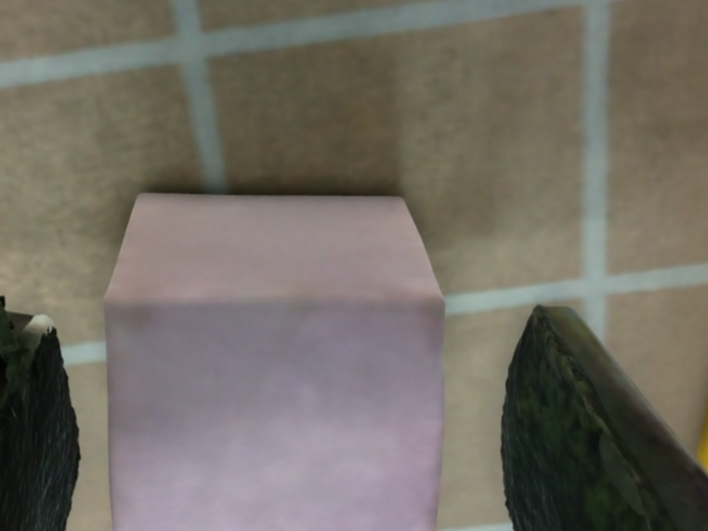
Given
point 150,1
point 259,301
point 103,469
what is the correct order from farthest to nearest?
point 103,469, point 150,1, point 259,301

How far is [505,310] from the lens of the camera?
13.6 centimetres

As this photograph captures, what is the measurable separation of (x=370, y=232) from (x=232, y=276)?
0.02m

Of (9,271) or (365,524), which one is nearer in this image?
(365,524)

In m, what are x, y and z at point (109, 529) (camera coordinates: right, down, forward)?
(-0.037, 0.040, 0.146)

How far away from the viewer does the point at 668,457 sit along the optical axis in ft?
0.28

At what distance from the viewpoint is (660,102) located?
0.411 ft

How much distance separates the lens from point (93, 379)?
134 mm

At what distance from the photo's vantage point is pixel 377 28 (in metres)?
0.12

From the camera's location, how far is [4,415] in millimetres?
87

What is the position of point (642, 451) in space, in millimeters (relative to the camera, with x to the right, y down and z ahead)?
(24, 16, 87)

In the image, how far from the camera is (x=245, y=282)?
0.10 m

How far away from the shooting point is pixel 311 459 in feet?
0.33

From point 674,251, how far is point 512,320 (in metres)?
0.02

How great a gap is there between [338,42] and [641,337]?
59 mm

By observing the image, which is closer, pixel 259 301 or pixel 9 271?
pixel 259 301

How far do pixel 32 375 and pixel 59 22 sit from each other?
4.4 cm
